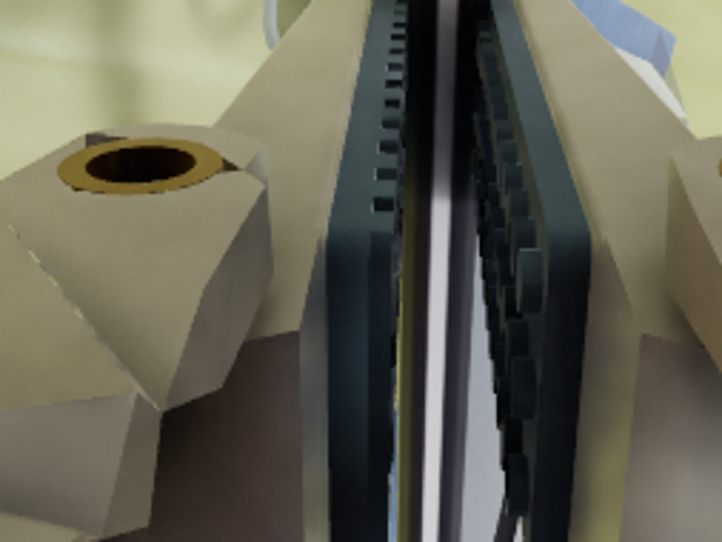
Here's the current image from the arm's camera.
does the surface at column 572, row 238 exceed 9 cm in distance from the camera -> no
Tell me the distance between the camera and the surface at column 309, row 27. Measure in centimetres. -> Estimated at 8.5 cm.
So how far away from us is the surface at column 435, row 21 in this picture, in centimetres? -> Maybe 9.7 cm.
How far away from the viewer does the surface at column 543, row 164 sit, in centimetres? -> The camera is 6.0 cm from the surface at column 543, row 164.
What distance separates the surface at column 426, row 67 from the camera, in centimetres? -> It's 10.0 cm away.
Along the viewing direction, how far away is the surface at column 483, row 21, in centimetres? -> Depth: 9.8 cm.
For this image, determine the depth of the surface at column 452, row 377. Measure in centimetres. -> That's 11.8 cm.
